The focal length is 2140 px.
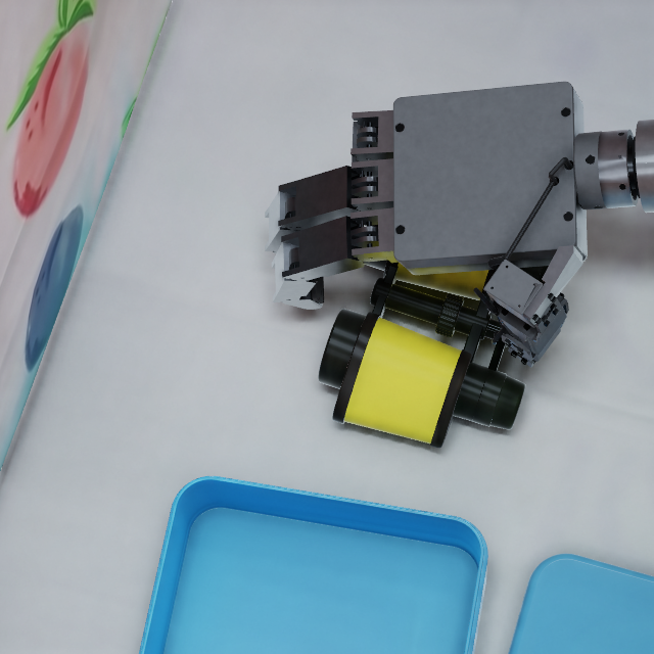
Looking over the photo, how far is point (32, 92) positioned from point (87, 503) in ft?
1.013

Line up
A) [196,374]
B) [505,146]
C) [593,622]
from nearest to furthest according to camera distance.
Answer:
[505,146] < [593,622] < [196,374]

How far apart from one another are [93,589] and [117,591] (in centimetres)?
1.4

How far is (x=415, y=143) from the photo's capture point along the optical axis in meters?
1.187

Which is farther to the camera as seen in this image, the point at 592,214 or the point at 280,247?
the point at 592,214

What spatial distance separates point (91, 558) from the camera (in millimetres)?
1299

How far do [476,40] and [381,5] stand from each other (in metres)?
0.068

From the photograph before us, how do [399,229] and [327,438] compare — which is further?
[327,438]

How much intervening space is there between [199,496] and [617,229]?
12.48 inches

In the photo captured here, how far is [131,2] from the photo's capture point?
4.229ft

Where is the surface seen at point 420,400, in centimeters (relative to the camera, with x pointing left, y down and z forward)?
(-5.6, 4.4, 127.8)

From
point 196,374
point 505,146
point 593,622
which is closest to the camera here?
point 505,146

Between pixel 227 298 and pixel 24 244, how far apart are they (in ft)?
0.667

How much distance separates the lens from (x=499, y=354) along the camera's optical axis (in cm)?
129.3

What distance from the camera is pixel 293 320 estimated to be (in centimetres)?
134.5

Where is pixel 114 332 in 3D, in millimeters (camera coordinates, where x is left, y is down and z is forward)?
(134, 4, 1349)

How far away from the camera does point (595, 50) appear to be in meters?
1.398

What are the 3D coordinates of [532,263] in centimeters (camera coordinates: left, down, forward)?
(-11.3, -3.5, 117.7)

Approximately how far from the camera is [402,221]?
1179 mm

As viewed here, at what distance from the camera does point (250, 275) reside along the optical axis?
1357mm

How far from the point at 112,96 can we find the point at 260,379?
0.646 ft

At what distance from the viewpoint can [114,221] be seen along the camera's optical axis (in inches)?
54.17
